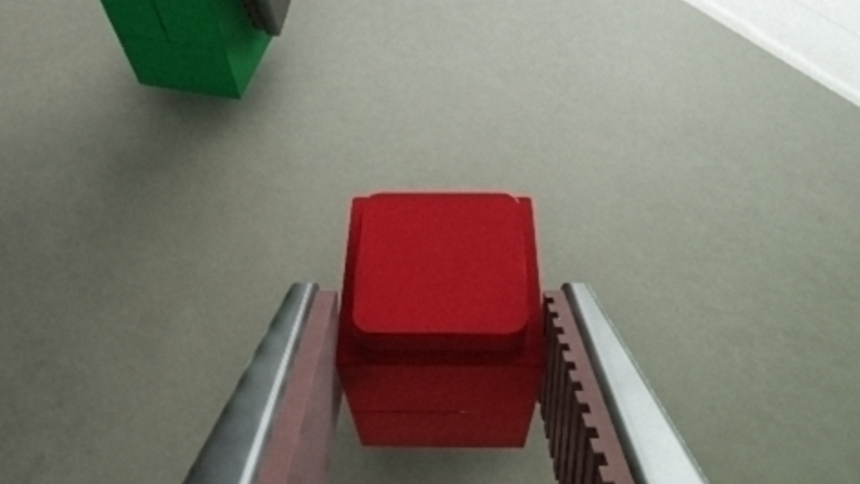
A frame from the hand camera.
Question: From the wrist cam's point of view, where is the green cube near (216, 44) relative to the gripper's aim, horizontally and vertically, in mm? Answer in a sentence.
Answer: Correction is 59 millimeters left and 32 millimeters up.

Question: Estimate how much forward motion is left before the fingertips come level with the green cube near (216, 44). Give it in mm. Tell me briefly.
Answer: Looks like 92 millimeters.

